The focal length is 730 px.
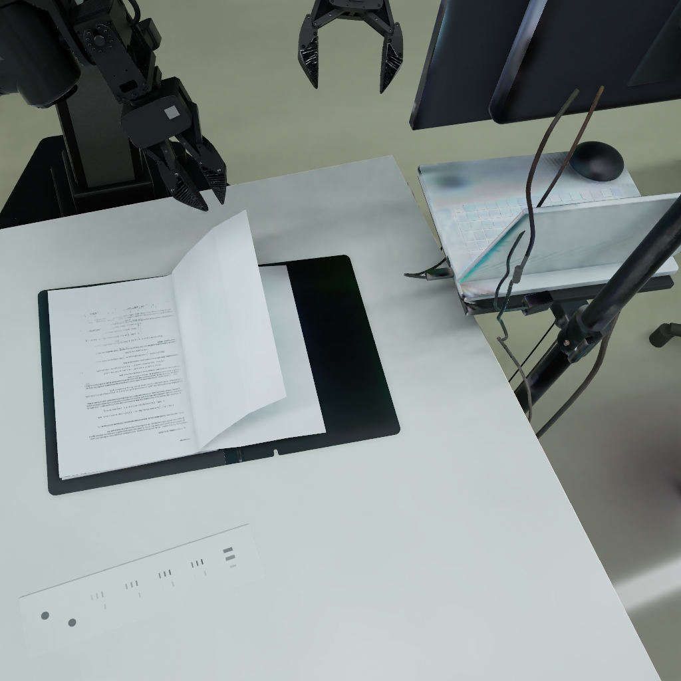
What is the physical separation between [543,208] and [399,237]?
1.472 feet

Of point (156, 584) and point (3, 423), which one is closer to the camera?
point (156, 584)

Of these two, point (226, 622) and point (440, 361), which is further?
point (440, 361)

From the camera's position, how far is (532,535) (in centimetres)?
103.0

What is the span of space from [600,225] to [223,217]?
2.010ft

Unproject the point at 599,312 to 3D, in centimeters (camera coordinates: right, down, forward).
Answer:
(35.7, -3.8, 100.1)

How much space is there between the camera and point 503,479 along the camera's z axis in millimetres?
1064

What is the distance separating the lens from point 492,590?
0.985 metres

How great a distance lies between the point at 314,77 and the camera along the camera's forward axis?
1.043m

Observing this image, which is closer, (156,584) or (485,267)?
(156,584)

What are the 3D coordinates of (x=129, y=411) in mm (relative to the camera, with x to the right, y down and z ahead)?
(-299, 101, 1027)

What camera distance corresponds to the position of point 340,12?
104.3cm

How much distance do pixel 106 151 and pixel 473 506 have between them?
1.069 m

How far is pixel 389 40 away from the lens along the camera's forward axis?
3.440ft

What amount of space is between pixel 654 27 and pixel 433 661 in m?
0.777

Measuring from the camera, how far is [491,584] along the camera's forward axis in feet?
3.246

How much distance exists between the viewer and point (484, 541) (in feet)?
3.335
